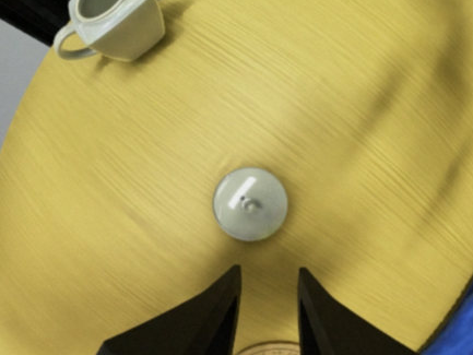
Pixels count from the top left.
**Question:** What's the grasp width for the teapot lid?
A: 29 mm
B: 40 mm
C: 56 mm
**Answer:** C

